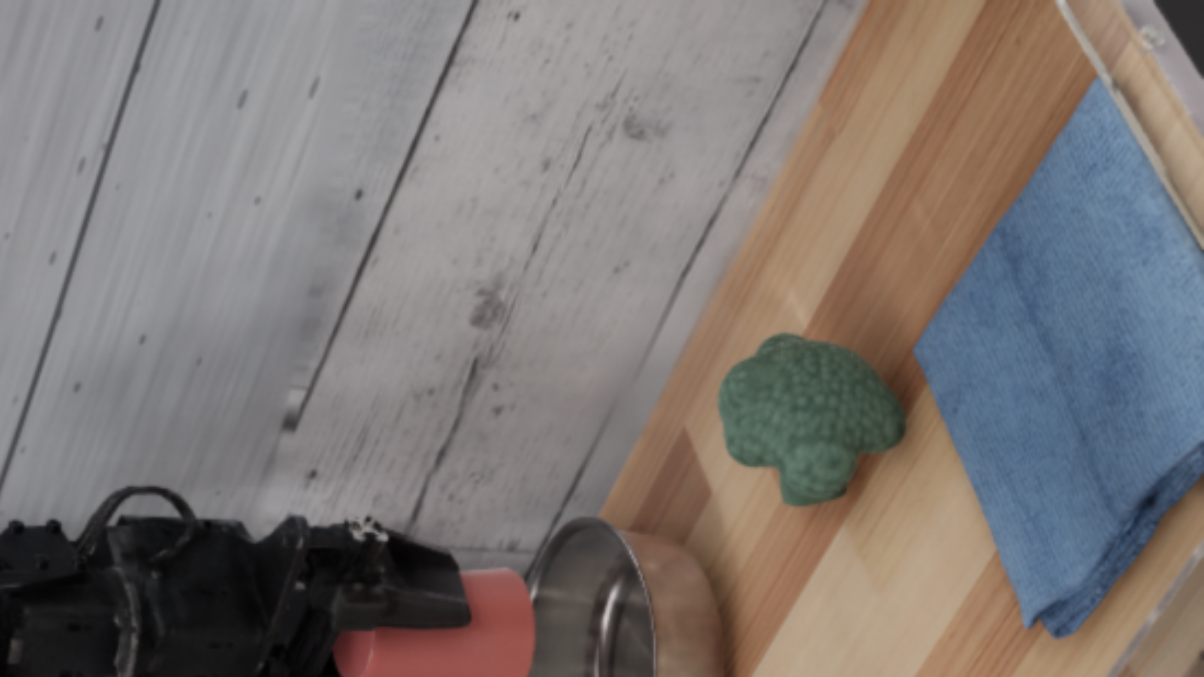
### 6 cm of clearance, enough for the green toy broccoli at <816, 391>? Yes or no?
Yes.

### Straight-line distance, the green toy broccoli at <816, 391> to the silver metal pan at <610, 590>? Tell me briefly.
About 18.2 cm apart.

